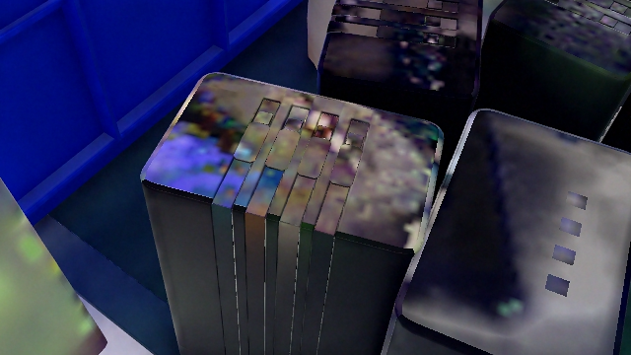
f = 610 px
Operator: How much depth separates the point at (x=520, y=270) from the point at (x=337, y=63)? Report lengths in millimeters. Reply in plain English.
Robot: The front-to-back separation from the point at (x=520, y=270) back to the point at (x=337, y=63) is 59 mm.
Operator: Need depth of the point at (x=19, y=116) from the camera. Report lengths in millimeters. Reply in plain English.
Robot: Relative to the camera, the point at (x=19, y=116) sits at a depth of 320 mm.
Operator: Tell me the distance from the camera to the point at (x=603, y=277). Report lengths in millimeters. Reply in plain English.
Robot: In camera coordinates, the point at (x=603, y=277) has a depth of 203 mm.
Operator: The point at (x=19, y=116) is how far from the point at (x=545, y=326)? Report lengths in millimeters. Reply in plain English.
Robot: Going straight from the point at (x=545, y=326) to the point at (x=19, y=116) covers 272 mm.
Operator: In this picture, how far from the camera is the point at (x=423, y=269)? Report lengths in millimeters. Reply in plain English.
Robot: The point at (x=423, y=269) is at a depth of 204 mm.
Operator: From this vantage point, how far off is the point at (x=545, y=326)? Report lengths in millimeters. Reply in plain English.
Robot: The camera is separated from the point at (x=545, y=326) by 192 mm.
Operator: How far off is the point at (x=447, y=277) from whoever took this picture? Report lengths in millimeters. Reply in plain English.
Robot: The camera is separated from the point at (x=447, y=277) by 202 mm.
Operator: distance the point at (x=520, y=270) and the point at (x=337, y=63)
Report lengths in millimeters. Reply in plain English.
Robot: The actual distance between the point at (x=520, y=270) and the point at (x=337, y=63) is close to 115 mm.
